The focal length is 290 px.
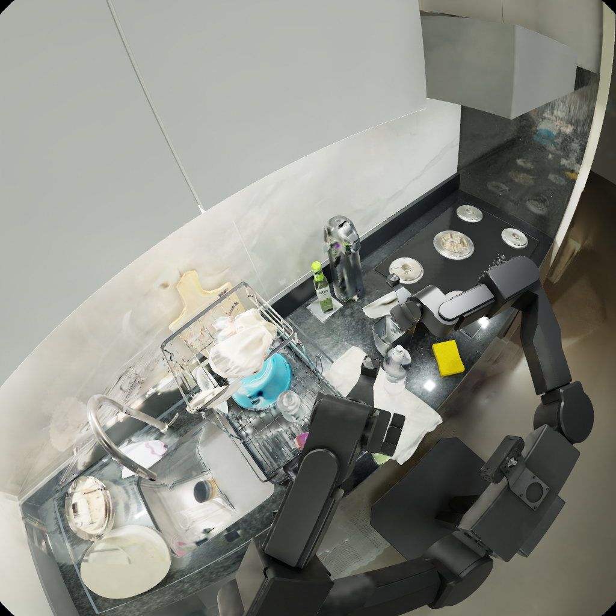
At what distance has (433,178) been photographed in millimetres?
1189

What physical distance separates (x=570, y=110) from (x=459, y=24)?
0.87 m

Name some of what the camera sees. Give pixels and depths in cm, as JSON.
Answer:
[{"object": "cream cloth", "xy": [248, 328], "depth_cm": 66.5}, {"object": "black glass cooktop", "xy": [468, 274], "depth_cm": 100.2}, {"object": "cream dish", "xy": [135, 549], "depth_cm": 59.7}, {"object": "black dish rack", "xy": [284, 343], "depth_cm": 62.2}]

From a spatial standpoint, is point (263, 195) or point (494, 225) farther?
point (494, 225)

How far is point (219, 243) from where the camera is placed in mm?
745

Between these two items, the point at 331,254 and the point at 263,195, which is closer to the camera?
the point at 263,195

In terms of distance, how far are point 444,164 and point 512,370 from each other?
1366 millimetres

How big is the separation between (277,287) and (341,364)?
0.33 m

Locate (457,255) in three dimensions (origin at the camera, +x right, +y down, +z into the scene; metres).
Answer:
(0.597, -0.210, 1.055)

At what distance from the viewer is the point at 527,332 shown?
1.851 feet

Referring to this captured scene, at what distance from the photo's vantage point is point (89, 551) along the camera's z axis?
22.62 inches

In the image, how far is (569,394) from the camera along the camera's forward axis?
1.387ft

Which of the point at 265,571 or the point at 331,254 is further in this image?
the point at 331,254

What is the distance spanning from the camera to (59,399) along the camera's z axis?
2.080 ft

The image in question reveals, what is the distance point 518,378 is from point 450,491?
928mm

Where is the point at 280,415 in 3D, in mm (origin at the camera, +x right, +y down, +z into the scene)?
(-81, 312, 812)

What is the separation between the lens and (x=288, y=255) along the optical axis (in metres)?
0.93

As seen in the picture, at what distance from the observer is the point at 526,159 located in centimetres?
91.3
